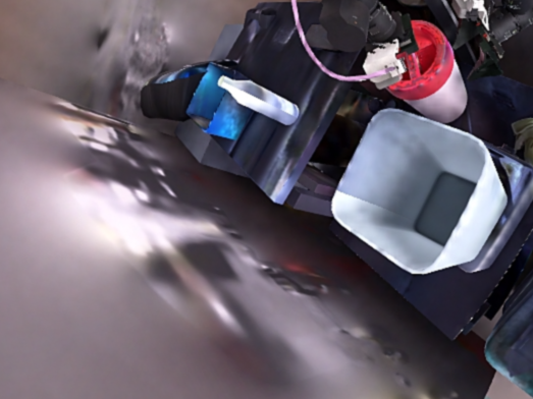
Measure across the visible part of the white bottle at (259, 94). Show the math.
True size ≈ 5.6 cm
Edge pixels: (252, 109), (263, 87)
Apparent size = √((263 - 252)² + (109 - 87)²) = 25 px
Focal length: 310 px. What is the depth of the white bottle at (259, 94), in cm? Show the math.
Depth = focal length × true size / apparent size = 310 × 5.6 / 25 = 69.4 cm
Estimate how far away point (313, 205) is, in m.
0.811
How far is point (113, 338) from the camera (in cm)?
35.5
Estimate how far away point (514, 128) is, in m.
0.530
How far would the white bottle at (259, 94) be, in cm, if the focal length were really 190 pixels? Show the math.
Depth = focal length × true size / apparent size = 190 × 5.6 / 25 = 42.6 cm
